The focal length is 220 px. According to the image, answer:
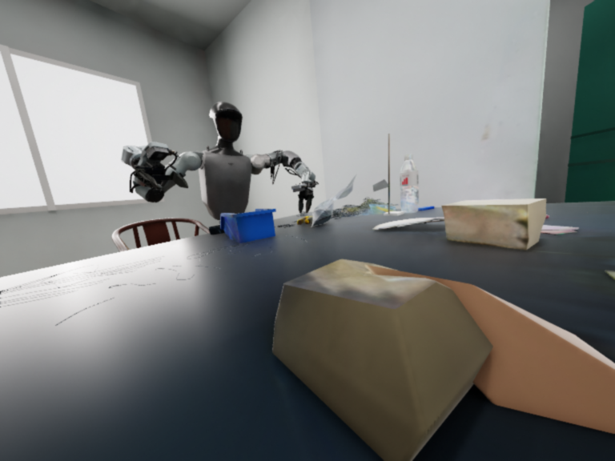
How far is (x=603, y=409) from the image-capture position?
97 millimetres

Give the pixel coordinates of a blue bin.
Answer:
(240,226)

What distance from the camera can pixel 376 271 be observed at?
15.5 cm

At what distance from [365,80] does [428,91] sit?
0.525 m

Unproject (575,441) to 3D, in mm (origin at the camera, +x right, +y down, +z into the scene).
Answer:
(115, 90, 92)

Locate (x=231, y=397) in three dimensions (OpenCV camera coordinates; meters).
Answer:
(-0.045, 0.100, 0.129)

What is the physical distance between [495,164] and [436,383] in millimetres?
1822

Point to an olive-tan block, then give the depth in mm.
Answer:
[359,325], 109 mm

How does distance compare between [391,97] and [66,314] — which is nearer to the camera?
[66,314]

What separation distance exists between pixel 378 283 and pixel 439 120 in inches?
73.11

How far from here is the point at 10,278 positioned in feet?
1.528

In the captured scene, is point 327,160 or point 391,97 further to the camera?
point 327,160

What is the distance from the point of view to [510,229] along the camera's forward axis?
328 millimetres

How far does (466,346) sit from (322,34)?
261.5 cm

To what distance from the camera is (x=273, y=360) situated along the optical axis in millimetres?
155

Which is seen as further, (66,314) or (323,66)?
(323,66)

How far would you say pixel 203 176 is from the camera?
2.931 ft

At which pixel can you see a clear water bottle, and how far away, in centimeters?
[407, 167], 81.6 centimeters

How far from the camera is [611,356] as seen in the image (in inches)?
5.15

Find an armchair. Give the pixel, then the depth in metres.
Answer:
[154,227], 1.659 metres

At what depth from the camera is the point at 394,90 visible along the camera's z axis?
168.1 centimetres
